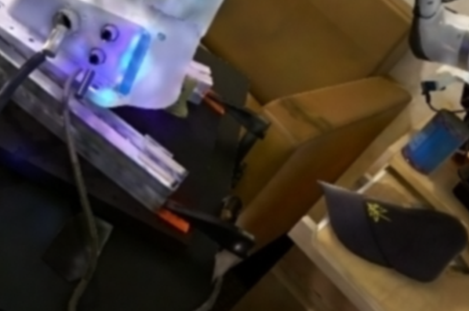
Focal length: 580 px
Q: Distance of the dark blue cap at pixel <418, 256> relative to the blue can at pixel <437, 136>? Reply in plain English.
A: The direct distance between the blue can at pixel <437, 136> and the dark blue cap at pixel <418, 256> works out to 28.2cm.
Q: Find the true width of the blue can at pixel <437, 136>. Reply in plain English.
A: The real-world width of the blue can at pixel <437, 136> is close to 7.2cm.
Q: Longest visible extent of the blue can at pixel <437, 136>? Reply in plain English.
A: The real-world length of the blue can at pixel <437, 136> comes to approximately 13.2cm.
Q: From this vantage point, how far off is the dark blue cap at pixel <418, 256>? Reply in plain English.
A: The camera is separated from the dark blue cap at pixel <418, 256> by 89.2cm.
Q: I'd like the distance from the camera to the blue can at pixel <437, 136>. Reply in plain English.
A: The blue can at pixel <437, 136> lies at roughly 108.5cm from the camera.
